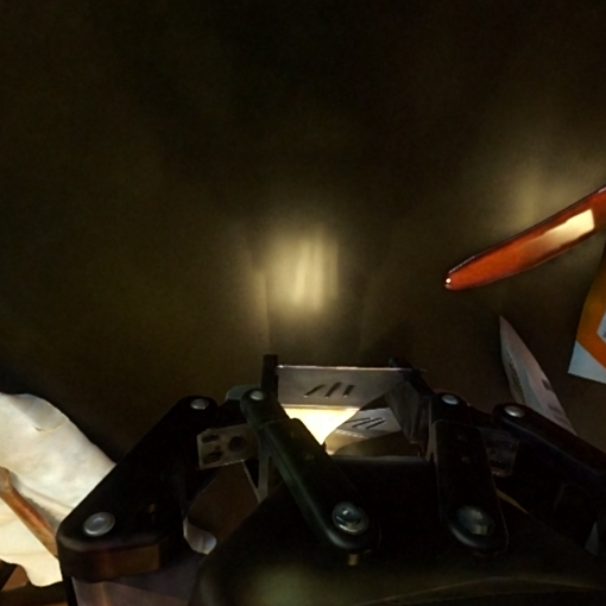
1. What's the distance from my viewpoint to point [334, 171]?
Its depth is about 6.4 inches.
2. camera to the silver slotted turner at pixel [316, 405] distance pls
It's 8.4 inches away.
3. Quick one: depth of point [459, 73]?
5.8 inches.
4. For this image, determine the depth of point [158, 55].
I'd say 5.3 inches.
5. Is point [563, 251] at less than 12 inches from the camera?
yes
6. Answer this for the image: point [493, 266] closer to the camera than point [101, 222]?
no
7. Say whether point [101, 290] is located less than 10 inches from the camera that shot this.
yes
